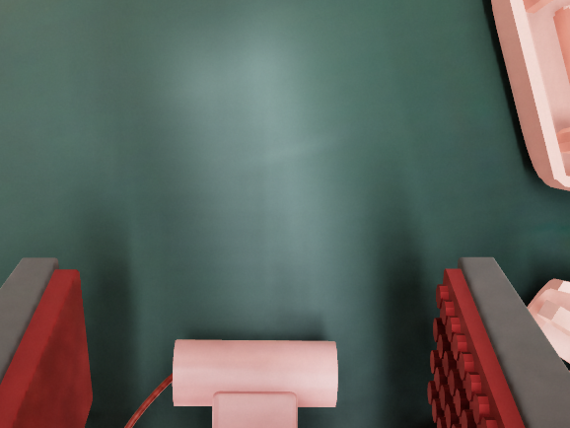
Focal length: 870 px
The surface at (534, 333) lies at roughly 4 in from the camera.
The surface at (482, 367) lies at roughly 4 in from the camera.
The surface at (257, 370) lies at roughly 6 in from the camera.
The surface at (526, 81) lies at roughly 6 in from the camera.
